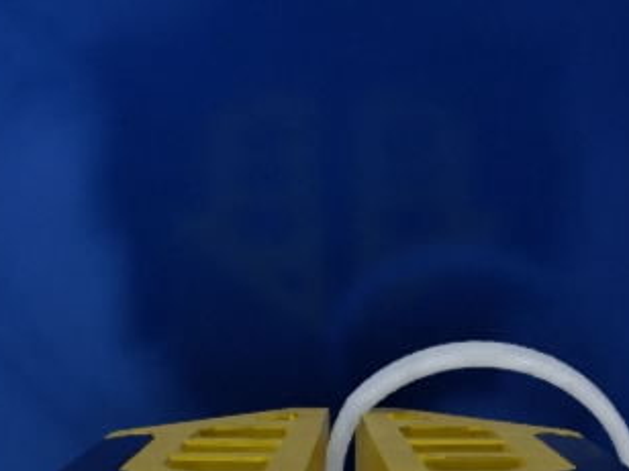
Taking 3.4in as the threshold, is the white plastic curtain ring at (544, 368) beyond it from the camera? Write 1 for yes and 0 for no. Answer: 1
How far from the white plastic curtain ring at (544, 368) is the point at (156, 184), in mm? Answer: Just about 59mm.
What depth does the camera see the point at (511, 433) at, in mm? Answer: The camera is 169mm from the point at (511, 433).
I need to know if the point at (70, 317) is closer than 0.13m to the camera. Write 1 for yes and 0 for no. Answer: 0
